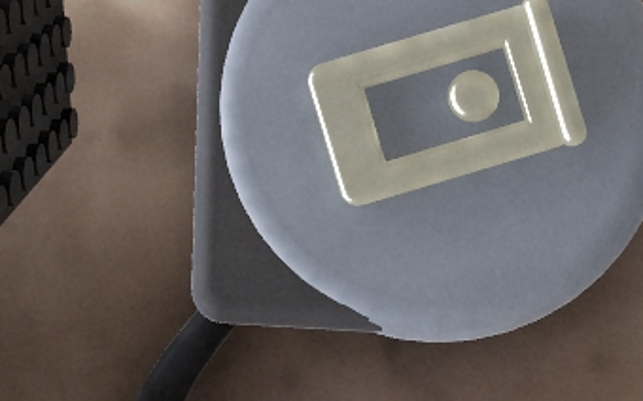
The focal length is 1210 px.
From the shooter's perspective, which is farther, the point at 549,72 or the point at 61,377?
the point at 61,377

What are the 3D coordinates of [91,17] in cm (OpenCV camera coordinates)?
(-3.1, -2.5, 17.0)

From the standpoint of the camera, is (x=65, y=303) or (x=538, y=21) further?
(x=65, y=303)

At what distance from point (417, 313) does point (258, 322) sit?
0.019 metres

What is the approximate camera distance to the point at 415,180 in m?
0.138

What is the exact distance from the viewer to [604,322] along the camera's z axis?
164 millimetres

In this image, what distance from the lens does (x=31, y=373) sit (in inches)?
6.67

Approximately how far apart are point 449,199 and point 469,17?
0.070 ft

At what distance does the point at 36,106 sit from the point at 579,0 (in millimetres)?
63

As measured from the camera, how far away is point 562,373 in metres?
0.165

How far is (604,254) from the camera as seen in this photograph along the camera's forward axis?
0.140m

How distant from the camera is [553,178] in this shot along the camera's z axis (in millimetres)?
140

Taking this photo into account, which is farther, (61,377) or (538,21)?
(61,377)

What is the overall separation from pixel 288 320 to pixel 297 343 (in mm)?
24

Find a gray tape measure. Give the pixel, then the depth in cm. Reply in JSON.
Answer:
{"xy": [496, 112], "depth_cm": 14.0}

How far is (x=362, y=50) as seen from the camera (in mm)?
142

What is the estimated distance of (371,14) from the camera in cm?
14.2

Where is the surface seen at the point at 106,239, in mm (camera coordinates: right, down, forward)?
(-29, 5, 169)
